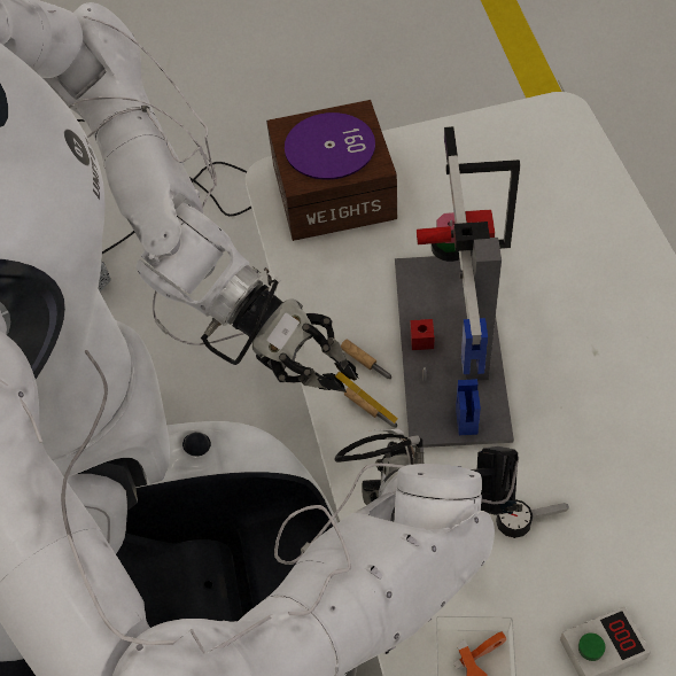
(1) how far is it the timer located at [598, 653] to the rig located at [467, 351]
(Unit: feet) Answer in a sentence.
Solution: The estimated distance from the rig located at [467, 351] to the timer located at [598, 653] is 1.2 ft.
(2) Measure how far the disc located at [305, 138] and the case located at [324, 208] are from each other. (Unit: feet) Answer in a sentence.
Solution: The straight-line distance between the disc located at [305, 138] and the case located at [324, 208] is 0.4 ft.
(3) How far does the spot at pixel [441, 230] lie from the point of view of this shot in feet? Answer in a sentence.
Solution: From where the picture was taken, the spot at pixel [441, 230] is about 4.4 ft away.
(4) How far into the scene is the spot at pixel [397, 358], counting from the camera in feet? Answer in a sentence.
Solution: The spot at pixel [397, 358] sits 5.0 ft from the camera.
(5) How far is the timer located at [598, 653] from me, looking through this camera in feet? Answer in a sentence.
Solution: In camera coordinates, the timer located at [598, 653] has a depth of 4.0 ft.
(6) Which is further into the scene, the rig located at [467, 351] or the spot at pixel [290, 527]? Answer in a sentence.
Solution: Between the spot at pixel [290, 527] and the rig located at [467, 351], the one that lies farther from the camera is the spot at pixel [290, 527].
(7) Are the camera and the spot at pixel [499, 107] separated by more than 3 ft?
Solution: Yes.
